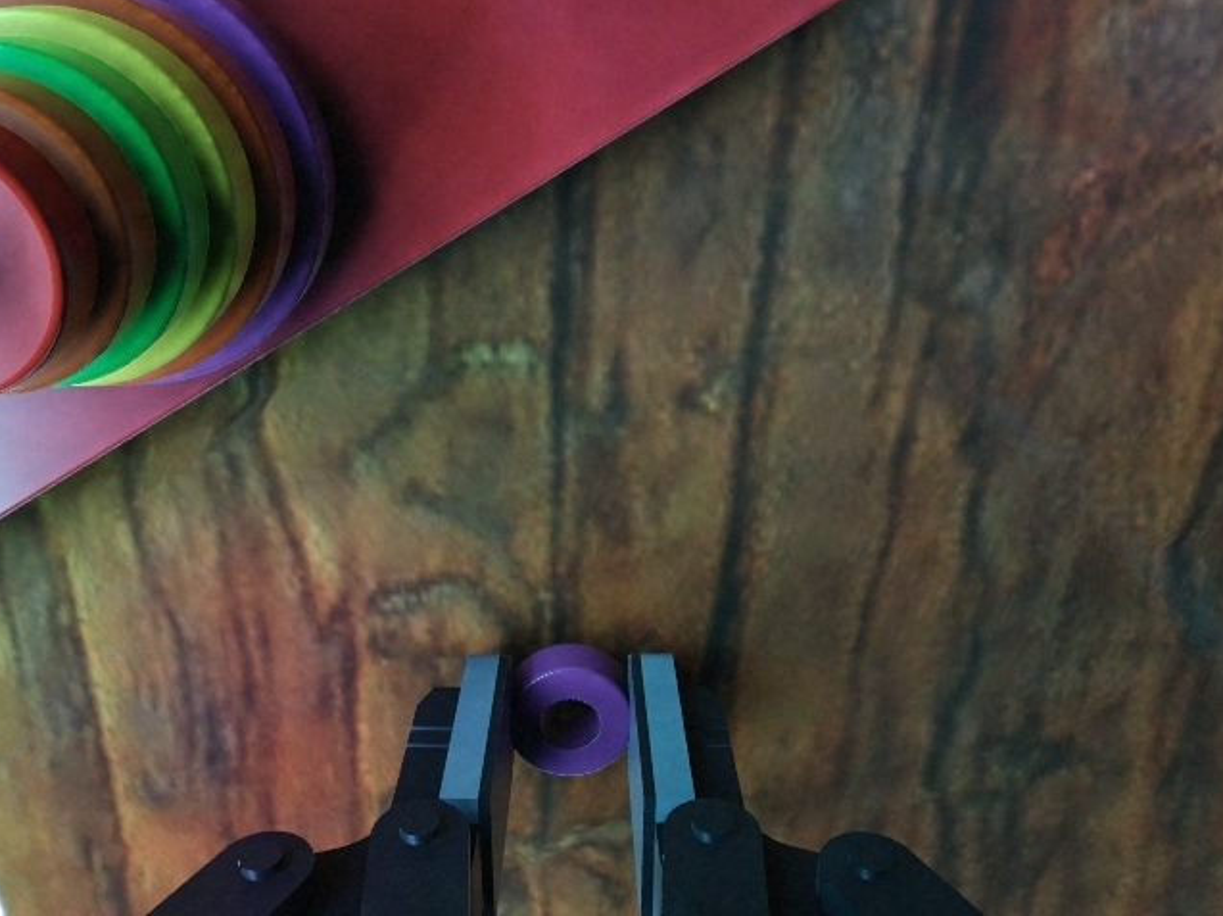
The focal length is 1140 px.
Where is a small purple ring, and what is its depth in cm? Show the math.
Pixel: (607, 682)
Edges: (570, 643), (570, 775)
Apparent span = 775 − 643 = 132 px
Actual span ≈ 2.2 cm
Depth = focal length × actual span ÷ apparent span = 1140 × 2.2 ÷ 132 = 19.0 cm
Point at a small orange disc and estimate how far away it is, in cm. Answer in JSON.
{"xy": [89, 143], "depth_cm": 10.4}
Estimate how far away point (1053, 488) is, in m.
0.18
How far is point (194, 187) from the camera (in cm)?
11.7
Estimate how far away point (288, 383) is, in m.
0.17
